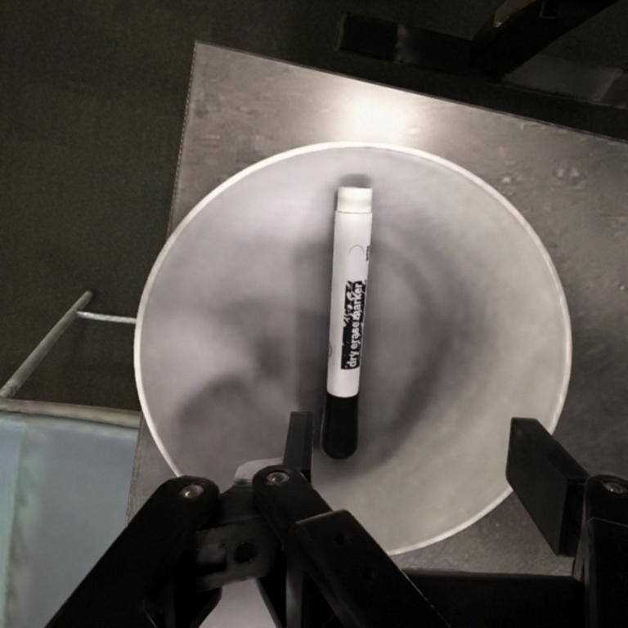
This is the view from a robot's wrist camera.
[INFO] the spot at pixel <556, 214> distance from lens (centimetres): 25.3
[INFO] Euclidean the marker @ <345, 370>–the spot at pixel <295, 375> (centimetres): 3.7
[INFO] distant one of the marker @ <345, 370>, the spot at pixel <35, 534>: spot at pixel <35, 534>
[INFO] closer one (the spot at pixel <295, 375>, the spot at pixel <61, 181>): spot at pixel <295, 375>
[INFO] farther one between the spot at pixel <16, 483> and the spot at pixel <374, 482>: spot at pixel <16, 483>
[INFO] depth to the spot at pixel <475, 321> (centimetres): 24.9
